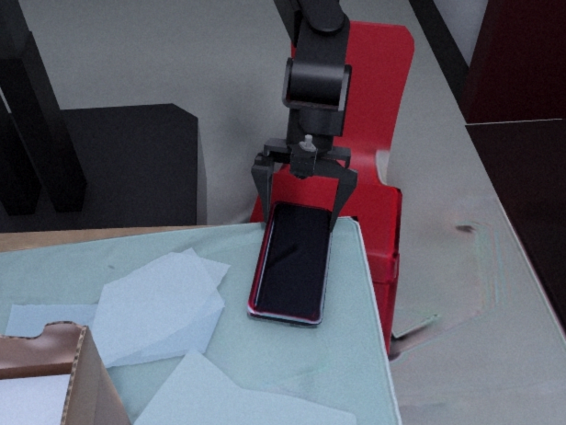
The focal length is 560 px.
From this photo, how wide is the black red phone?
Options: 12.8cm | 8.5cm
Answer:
8.5cm
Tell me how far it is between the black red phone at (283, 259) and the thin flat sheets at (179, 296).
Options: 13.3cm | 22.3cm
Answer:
13.3cm
